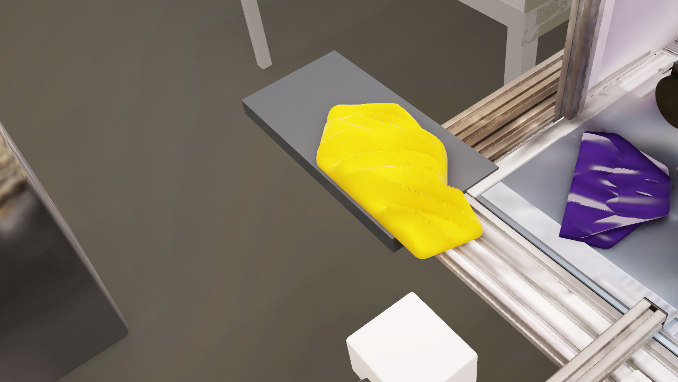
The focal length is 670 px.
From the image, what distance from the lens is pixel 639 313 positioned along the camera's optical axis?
0.713 m

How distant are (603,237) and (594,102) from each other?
263 millimetres

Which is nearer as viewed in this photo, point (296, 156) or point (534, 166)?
point (534, 166)

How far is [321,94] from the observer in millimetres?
1074

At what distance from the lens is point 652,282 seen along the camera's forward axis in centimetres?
77.1

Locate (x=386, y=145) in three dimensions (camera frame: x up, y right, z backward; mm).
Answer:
(63, 66, -920)

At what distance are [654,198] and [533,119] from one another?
8.68 inches

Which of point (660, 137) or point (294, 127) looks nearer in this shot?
point (660, 137)

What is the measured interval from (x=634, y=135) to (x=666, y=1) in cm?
23.2

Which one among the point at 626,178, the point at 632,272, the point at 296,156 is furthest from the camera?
the point at 296,156

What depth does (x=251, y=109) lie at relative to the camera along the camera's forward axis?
3.514 ft

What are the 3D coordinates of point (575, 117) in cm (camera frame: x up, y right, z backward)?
(10.7, 34.5, -97.1)

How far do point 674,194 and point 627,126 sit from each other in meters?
0.135

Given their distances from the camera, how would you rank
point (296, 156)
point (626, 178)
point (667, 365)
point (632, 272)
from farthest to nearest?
1. point (296, 156)
2. point (626, 178)
3. point (632, 272)
4. point (667, 365)

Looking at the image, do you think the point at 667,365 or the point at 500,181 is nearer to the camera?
the point at 667,365

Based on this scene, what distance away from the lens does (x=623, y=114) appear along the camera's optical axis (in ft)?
3.161

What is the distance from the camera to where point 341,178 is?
91.1 cm

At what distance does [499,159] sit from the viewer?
0.932 metres

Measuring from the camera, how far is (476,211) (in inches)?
34.95

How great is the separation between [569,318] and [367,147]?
0.344m

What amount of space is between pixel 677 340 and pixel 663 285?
0.075 metres

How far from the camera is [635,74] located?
1.019m

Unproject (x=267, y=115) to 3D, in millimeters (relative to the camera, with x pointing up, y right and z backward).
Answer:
(120, -114, -1055)
